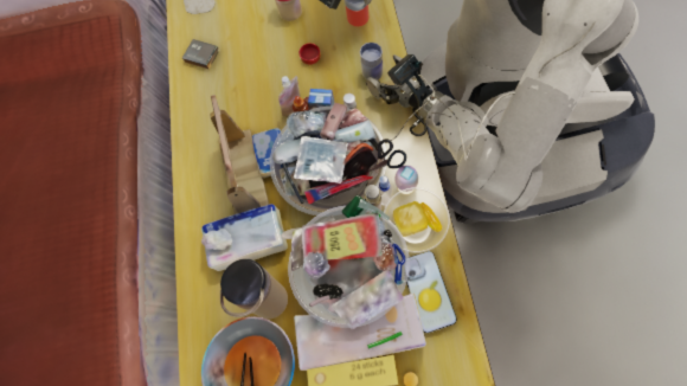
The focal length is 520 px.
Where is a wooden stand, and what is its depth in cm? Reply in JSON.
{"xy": [239, 165], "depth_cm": 118.1}
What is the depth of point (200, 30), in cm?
135.3
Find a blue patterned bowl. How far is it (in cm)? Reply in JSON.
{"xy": [270, 377], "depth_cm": 98.4}
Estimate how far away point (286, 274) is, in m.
1.09
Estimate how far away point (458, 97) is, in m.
1.29
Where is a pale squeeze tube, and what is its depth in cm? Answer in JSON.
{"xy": [366, 129], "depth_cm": 113.6}
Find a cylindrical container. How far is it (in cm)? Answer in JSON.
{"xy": [374, 56], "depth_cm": 122.2}
